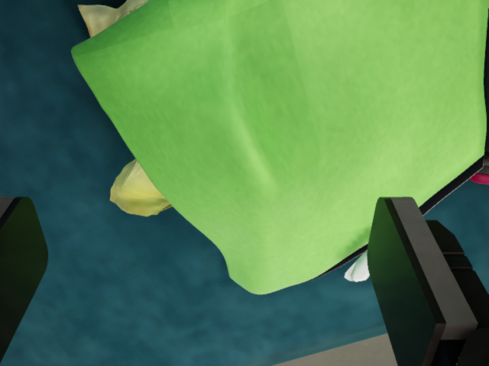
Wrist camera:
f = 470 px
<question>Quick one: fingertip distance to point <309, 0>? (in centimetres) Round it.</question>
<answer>8 centimetres.</answer>
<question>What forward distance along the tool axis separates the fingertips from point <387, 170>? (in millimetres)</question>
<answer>67 millimetres.</answer>
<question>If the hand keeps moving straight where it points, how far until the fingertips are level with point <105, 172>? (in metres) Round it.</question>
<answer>0.11 metres.</answer>
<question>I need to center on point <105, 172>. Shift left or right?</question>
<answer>Left.</answer>
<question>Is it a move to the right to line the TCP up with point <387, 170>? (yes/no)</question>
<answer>Yes.</answer>
